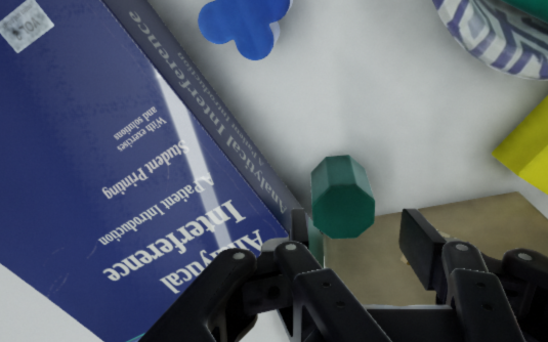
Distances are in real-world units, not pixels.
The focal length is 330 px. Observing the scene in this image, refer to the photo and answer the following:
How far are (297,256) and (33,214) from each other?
184 millimetres

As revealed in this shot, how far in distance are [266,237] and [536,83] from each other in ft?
0.60

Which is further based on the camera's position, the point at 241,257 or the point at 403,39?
the point at 403,39

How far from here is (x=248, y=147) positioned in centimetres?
21.0

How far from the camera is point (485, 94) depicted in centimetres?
19.6

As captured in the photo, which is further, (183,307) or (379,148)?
(379,148)

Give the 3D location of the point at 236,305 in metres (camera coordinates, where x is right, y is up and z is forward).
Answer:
(-0.013, -0.046, 0.114)

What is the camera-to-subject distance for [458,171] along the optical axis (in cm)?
22.1

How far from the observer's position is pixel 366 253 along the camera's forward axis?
0.697 ft

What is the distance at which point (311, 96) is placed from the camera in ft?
0.67

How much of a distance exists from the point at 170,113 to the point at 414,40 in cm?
14.0

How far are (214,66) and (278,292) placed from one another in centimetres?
14.0

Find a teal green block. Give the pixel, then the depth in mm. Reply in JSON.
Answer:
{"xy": [345, 215], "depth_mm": 196}

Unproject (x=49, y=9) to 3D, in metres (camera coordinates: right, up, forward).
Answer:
(-0.100, 0.072, 0.153)

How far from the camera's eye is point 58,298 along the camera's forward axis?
245 millimetres

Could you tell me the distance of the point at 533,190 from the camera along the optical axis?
0.733ft

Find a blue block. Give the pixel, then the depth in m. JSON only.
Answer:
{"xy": [261, 3], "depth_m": 0.146}

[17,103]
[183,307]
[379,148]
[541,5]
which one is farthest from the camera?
[379,148]

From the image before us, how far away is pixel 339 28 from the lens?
185 millimetres
